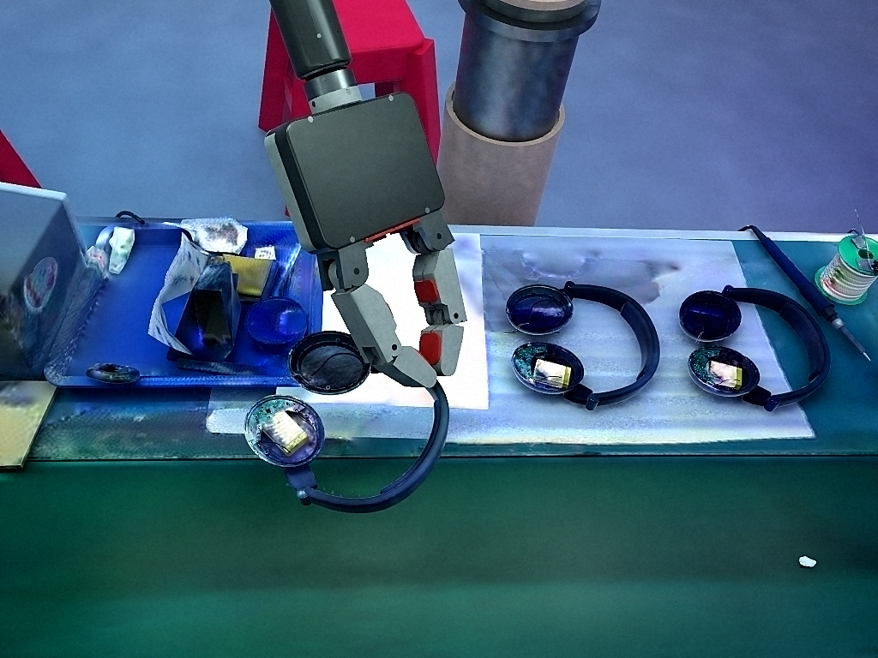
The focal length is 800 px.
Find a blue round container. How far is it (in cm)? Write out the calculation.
Pixel: (285, 315)
Opposite edges: (255, 344), (295, 301)
Size in pixels = sqrt((295 - 255)**2 + (344 - 301)**2) = 59 px
True size ~ 6.8 cm
Depth = focal length * true size / size in pixels = 800 * 6.8 / 59 = 92.2 cm
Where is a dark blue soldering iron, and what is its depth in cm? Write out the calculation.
Pixel: (798, 278)
Opposite edges: (760, 242), (865, 351)
Size in pixels = sqrt((865 - 760)**2 + (351 - 242)**2) = 151 px
True size ~ 19.6 cm
Depth = focal length * true size / size in pixels = 800 * 19.6 / 151 = 103.8 cm
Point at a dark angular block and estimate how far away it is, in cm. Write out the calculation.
Pixel: (218, 282)
Opposite edges: (212, 374), (230, 262)
Size in pixels = sqrt((230 - 212)**2 + (374 - 262)**2) = 113 px
True size ~ 12.3 cm
Depth = focal length * true size / size in pixels = 800 * 12.3 / 113 = 87.1 cm
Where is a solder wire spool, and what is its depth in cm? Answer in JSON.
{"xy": [847, 268], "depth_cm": 99.3}
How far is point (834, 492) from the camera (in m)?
0.866
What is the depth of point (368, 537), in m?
0.782
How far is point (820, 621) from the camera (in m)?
0.778
